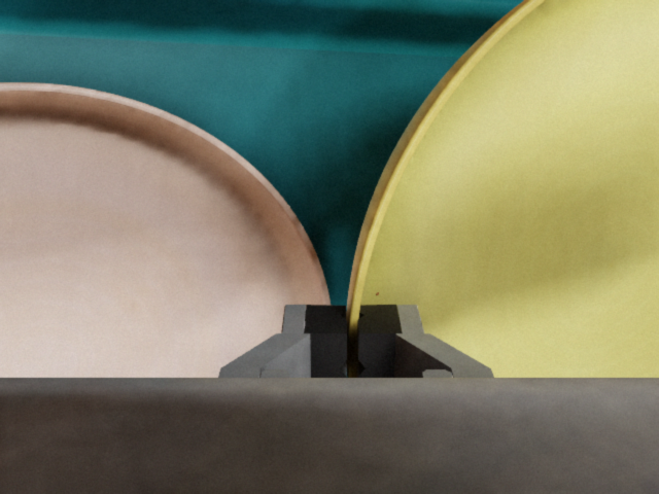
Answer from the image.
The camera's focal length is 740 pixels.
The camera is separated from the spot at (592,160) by 20.2 cm.
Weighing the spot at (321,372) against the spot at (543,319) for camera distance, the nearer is the spot at (321,372).
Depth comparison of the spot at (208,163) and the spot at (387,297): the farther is the spot at (208,163).
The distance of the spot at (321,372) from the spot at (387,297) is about 3.6 cm.
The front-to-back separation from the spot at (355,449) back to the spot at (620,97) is 8.8 cm.
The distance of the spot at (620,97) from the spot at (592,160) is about 1.8 cm.
